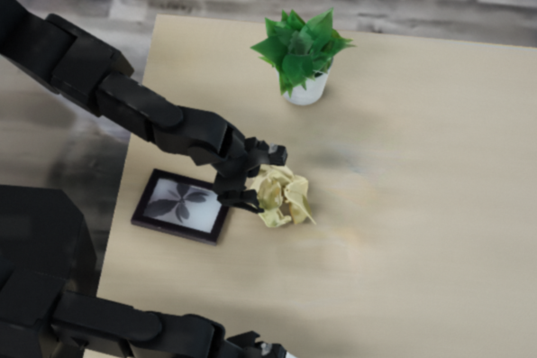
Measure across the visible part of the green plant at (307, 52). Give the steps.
Real size ≈ 14.5 cm
Endpoints: (282, 13), (326, 80)
Size in pixels = √((326 - 282)² + (80 - 13)²) = 80 px
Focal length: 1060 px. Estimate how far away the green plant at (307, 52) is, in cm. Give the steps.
Distance from the camera = focal length × real size / size in pixels = 1060 × 14.5 / 80 = 192.1 cm
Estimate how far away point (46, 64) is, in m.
1.731
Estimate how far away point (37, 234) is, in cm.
236.4
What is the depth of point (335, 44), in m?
1.912
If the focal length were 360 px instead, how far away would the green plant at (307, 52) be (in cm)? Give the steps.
Distance from the camera = focal length × real size / size in pixels = 360 × 14.5 / 80 = 65.2 cm
